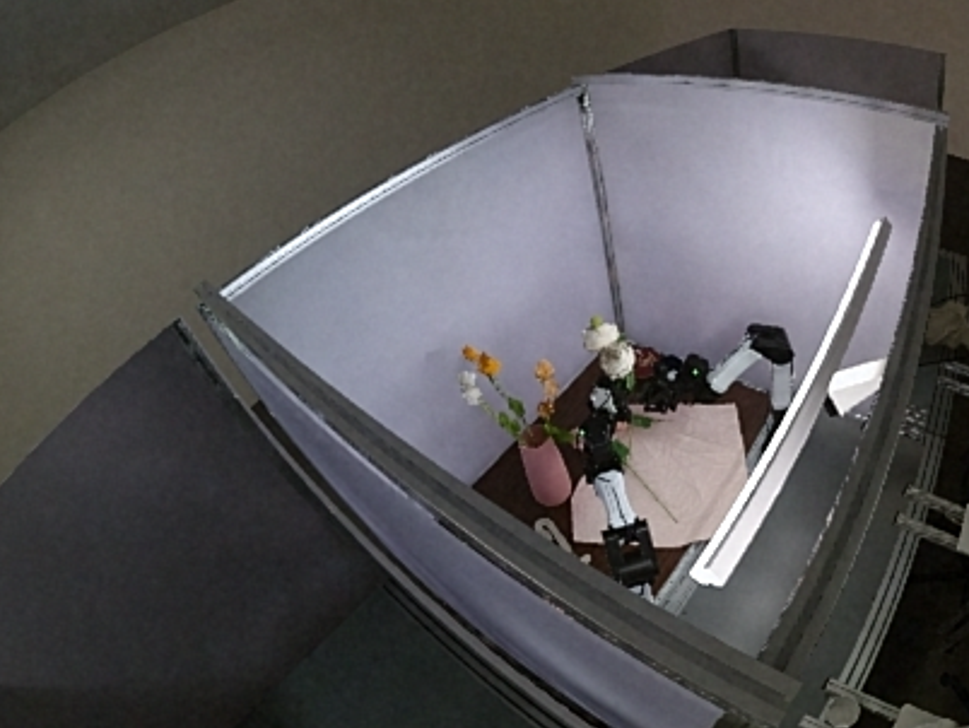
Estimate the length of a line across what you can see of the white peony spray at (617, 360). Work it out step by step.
Real size: about 17.6 cm
Opposite edges: (590, 324), (633, 381)
Size in the image = sqrt((633 - 590)^2 + (381 - 324)^2) = 71 px
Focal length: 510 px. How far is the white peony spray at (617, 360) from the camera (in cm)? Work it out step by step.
Distance from the camera = focal length * real size / size in the image = 510 * 17.6 / 71 = 126.4 cm
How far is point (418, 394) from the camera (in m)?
1.379
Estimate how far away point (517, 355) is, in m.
1.650
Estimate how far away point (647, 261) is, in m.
1.766
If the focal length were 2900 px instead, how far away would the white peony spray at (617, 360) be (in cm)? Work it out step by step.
Distance from the camera = focal length * real size / size in the image = 2900 * 17.6 / 71 = 718.9 cm
